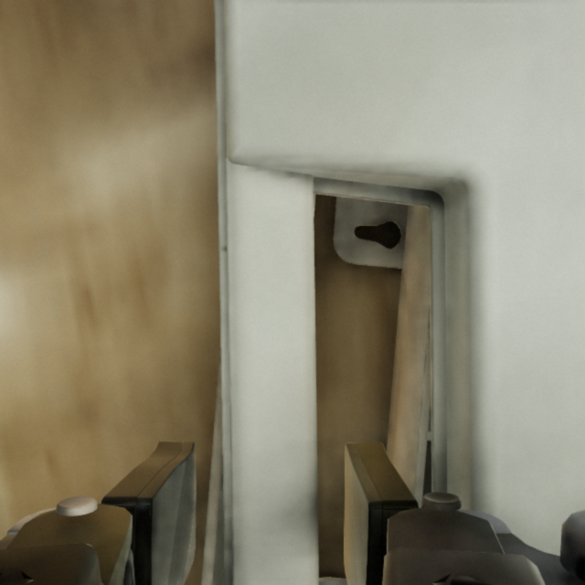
point (435, 469) camera distance:
12.4 centimetres.
point (104, 579) camera distance:
6.1 centimetres.
point (543, 499) camera distance:
10.3 centimetres.
point (338, 405) camera distance:
16.9 centimetres.
point (507, 151) camera distance:
10.3 centimetres.
